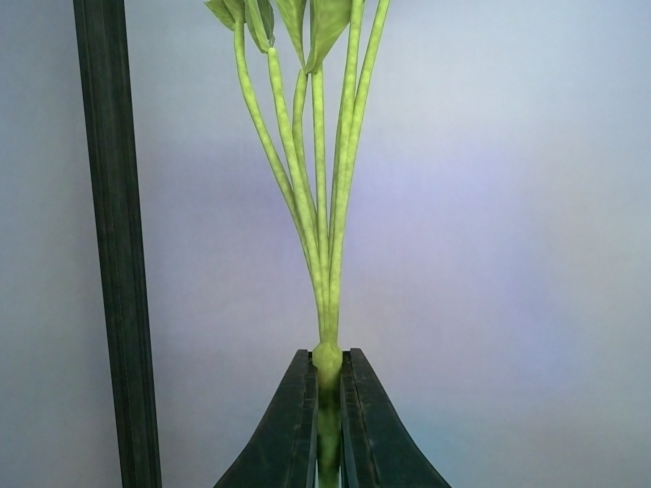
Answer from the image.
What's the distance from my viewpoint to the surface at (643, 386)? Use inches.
Around 12.8 inches
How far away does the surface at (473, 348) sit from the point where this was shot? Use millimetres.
Around 338 millimetres
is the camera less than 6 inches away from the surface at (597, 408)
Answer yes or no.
No
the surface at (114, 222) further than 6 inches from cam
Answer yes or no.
Yes
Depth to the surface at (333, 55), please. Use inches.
Around 12.1 inches
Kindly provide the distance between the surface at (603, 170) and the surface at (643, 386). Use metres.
Around 0.216 metres
